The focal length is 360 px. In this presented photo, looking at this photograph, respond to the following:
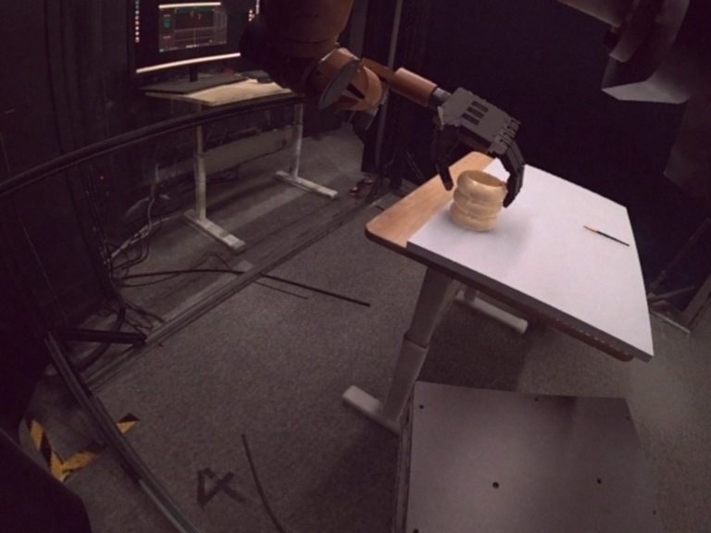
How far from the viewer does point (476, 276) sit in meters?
0.595

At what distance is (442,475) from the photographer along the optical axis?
522mm

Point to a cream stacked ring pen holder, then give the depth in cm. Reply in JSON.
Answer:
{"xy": [482, 197], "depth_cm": 65.5}

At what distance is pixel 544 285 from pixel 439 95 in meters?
0.408

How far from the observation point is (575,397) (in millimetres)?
663

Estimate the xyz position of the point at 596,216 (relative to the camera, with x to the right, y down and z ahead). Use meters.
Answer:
(0.701, -0.144, 0.888)

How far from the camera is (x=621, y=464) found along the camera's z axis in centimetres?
52.1

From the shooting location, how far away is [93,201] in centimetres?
111.9

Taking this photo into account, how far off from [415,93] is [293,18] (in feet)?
1.223

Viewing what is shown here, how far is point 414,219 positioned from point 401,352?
308 millimetres

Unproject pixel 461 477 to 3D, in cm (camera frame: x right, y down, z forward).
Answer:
(17.7, 35.3, 52.0)

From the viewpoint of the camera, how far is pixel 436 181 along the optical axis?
94.3cm

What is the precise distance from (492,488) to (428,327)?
357 millimetres

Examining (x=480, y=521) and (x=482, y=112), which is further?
(x=482, y=112)

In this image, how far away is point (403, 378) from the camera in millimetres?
863

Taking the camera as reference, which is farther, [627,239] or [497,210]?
[627,239]

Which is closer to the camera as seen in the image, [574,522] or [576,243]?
[574,522]

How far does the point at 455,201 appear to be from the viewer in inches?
27.62
